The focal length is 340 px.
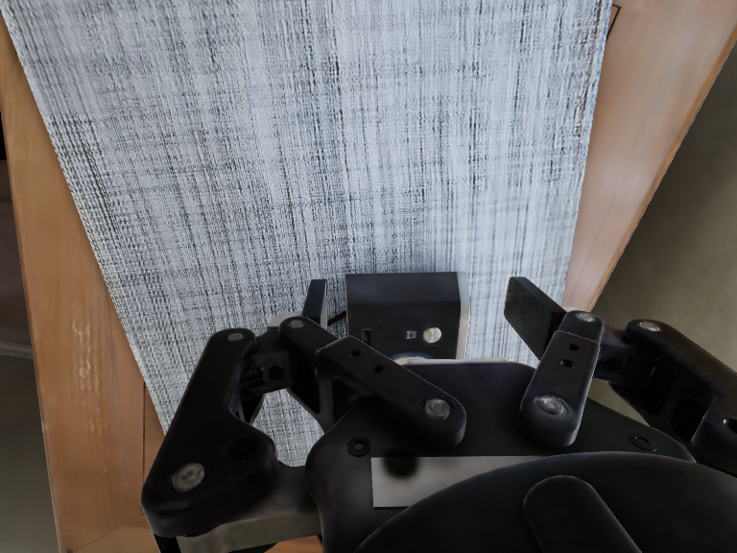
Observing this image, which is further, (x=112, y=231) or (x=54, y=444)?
(x=54, y=444)

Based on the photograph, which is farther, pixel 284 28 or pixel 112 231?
pixel 112 231

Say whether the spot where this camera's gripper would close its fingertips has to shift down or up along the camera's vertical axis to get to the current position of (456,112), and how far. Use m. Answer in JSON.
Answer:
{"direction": "up", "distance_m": 0.105}

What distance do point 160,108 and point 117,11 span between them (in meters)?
0.05

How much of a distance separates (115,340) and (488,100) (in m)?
0.31

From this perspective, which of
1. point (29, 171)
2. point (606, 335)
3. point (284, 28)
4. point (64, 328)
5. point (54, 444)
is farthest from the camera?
point (54, 444)

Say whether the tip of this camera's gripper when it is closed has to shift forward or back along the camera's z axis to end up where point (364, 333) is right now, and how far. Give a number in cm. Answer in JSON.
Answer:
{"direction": "forward", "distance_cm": 2.0}

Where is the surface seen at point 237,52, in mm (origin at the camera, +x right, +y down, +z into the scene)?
(-74, -127, 194)

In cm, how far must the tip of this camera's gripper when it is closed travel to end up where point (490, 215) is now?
9.9

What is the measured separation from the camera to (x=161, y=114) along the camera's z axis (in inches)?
7.98

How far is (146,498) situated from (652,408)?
0.456ft

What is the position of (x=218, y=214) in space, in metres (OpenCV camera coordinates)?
(-0.100, -0.041, 0.227)

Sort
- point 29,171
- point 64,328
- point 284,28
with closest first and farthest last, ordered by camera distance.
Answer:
1. point 284,28
2. point 29,171
3. point 64,328

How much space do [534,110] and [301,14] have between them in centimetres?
14.7

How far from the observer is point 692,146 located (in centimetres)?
30.4

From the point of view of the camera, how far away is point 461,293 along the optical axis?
0.20 m

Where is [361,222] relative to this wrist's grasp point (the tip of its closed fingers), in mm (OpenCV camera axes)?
(-28, -41, 60)

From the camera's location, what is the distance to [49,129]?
201mm

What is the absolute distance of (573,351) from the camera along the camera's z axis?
9.4 cm

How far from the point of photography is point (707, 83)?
0.702 ft

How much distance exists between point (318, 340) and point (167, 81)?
0.621 ft

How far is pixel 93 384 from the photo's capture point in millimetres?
272

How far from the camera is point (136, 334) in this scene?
0.26 meters

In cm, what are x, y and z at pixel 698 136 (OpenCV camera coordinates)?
(29.0, -12.3, 30.1)

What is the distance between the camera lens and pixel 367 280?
0.22m

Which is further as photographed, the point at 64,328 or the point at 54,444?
the point at 54,444

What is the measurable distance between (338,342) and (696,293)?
1.071 ft
